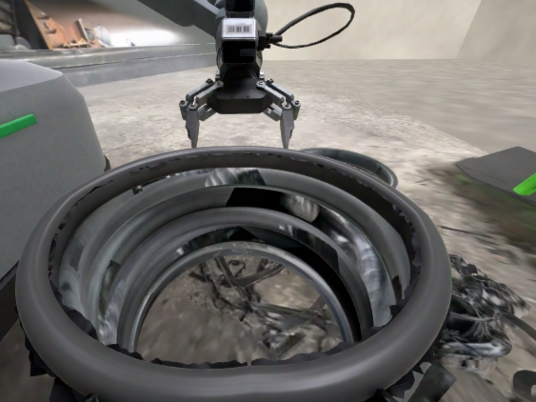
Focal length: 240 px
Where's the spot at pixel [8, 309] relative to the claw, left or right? Left, as far as I can tell.
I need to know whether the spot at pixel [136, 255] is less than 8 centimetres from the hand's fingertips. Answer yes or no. No.
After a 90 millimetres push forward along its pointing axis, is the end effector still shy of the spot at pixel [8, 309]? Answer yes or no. Yes.
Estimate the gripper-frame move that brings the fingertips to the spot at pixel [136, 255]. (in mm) Move 110 millimetres to the left, 13 millimetres down and 160 millimetres forward.
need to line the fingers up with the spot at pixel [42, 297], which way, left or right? That's left.
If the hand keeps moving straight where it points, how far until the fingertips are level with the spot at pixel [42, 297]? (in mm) Looks like 13 millimetres.
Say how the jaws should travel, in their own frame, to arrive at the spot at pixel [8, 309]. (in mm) In the end effector's frame, the offset from the fingertips to the spot at pixel [8, 309] is 221 millimetres to the left, 52 millimetres down and 123 millimetres forward.
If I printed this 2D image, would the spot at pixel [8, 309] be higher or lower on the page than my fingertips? The spot at pixel [8, 309] is higher in the 2D image.
